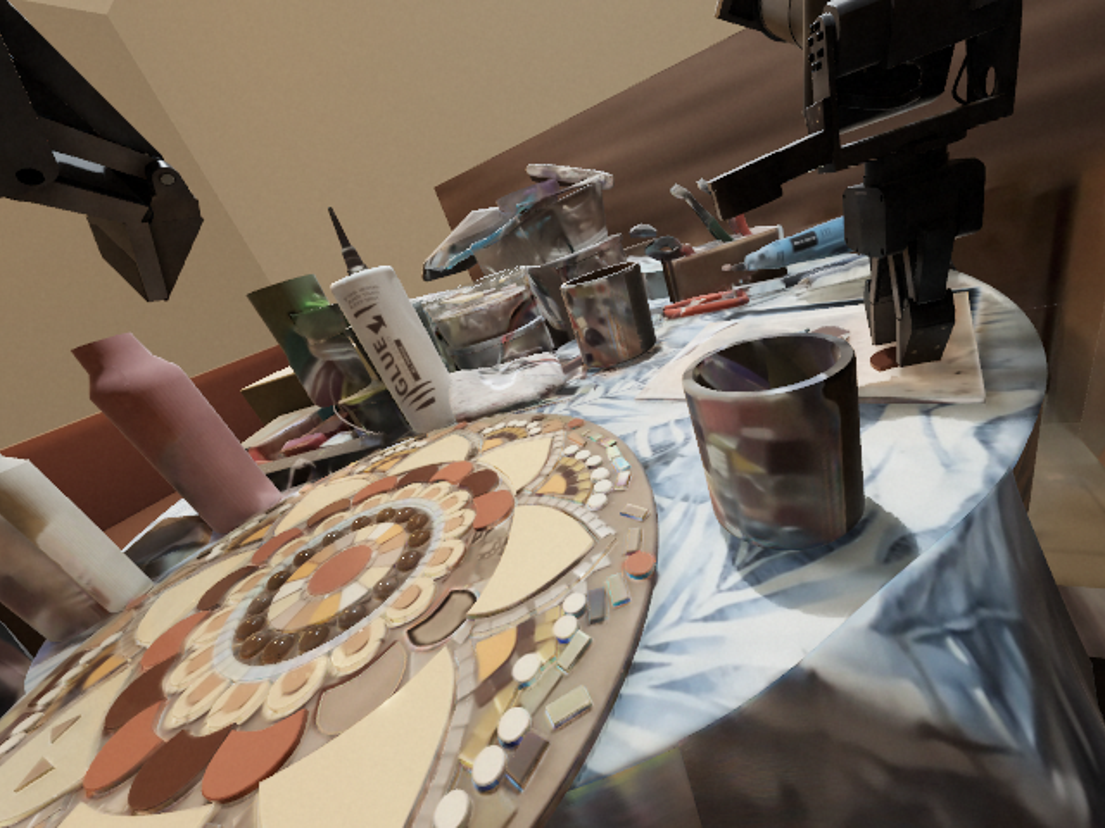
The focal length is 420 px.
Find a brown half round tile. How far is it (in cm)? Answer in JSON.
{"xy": [163, 785], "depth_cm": 20.3}
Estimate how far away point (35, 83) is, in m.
0.11
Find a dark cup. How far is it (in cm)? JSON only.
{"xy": [765, 442], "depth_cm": 19.4}
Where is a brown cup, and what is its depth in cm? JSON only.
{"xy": [598, 330], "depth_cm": 55.5}
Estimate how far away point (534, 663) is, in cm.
19.9
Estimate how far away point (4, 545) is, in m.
0.34
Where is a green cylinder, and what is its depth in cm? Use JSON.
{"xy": [327, 375], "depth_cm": 60.0}
